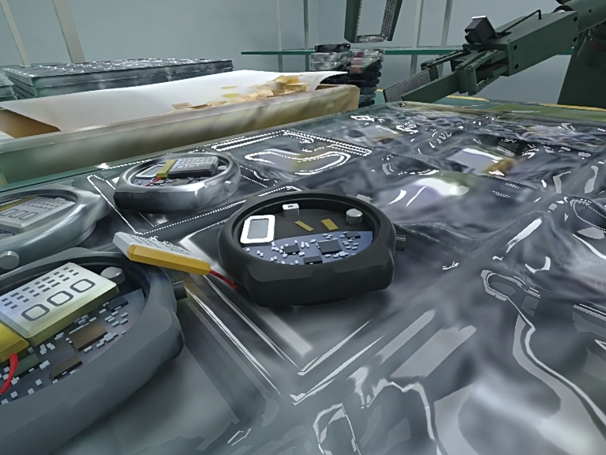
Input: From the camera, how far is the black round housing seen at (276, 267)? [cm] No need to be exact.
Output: 7 cm.
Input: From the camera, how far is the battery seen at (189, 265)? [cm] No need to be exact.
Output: 7 cm.
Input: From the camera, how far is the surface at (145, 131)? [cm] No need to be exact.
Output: 19 cm.
